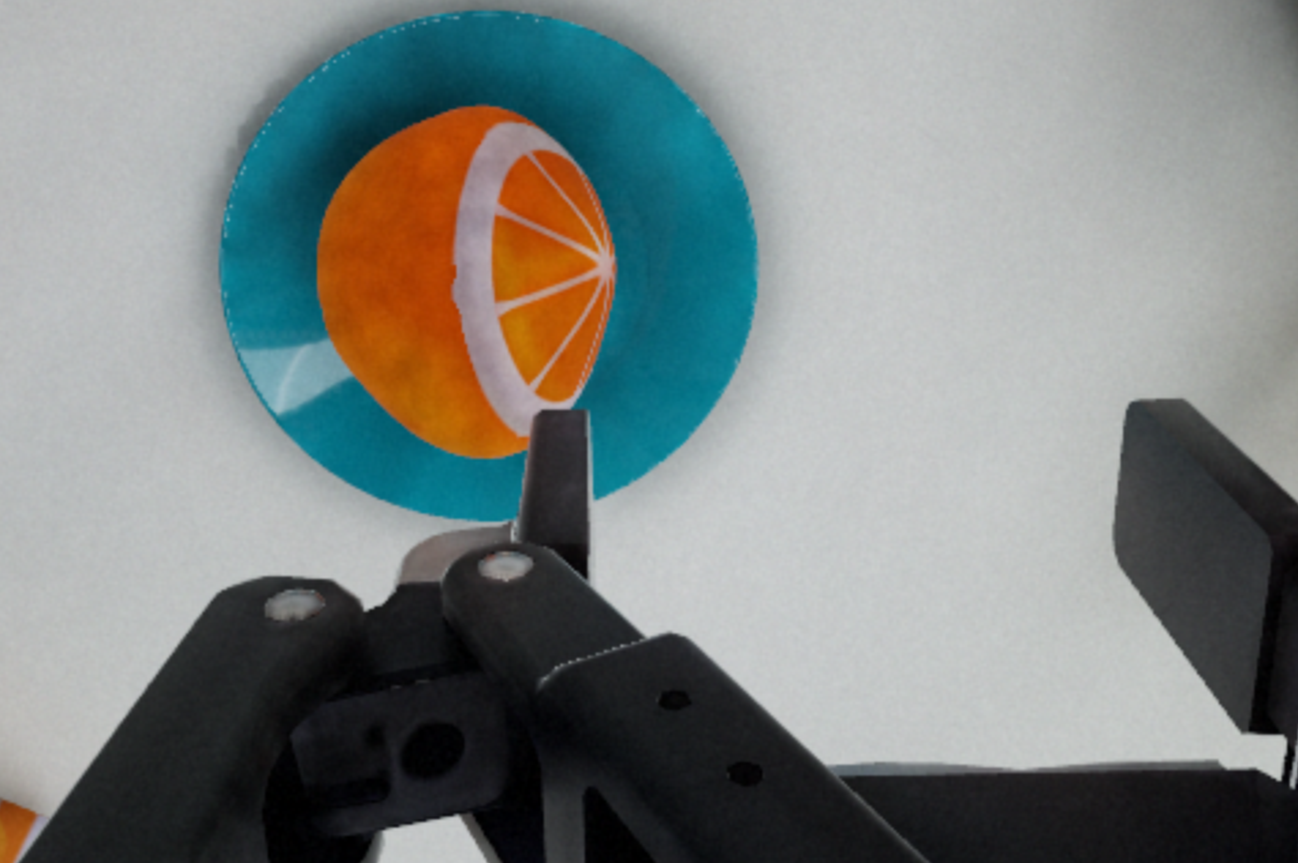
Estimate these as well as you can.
required jaw opening for the plush orange at (482, 249) ... 5 cm
